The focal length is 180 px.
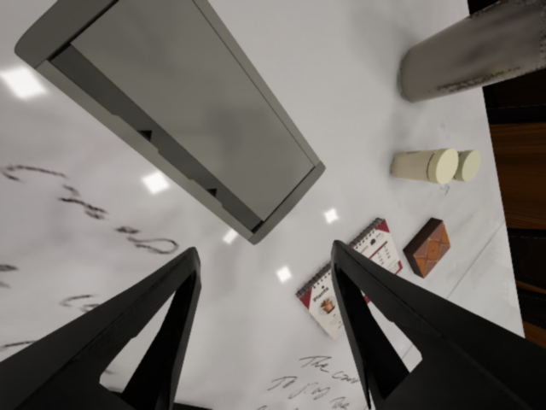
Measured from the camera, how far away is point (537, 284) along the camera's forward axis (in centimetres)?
85.2

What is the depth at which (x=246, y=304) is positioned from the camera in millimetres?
276

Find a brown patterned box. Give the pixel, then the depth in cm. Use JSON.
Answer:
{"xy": [432, 240], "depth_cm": 38.9}

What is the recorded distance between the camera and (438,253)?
41.3 centimetres

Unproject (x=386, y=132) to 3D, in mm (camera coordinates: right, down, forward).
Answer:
(186, -119, 300)

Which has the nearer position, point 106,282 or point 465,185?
point 106,282

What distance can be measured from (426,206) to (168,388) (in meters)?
0.493

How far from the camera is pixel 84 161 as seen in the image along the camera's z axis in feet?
0.559

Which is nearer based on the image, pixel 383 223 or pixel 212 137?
pixel 212 137

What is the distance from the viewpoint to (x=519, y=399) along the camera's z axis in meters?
0.029

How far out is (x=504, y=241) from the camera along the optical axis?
1.970 feet

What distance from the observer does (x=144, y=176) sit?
0.625ft

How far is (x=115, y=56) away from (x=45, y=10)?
48 millimetres

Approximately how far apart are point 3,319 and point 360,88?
482 millimetres

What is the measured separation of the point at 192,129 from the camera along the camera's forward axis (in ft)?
0.636

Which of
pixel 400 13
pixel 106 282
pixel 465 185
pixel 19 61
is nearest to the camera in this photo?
pixel 19 61

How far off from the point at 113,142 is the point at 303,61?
22.9 cm

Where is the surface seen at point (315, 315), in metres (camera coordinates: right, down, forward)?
(0.075, 0.195, 0.321)
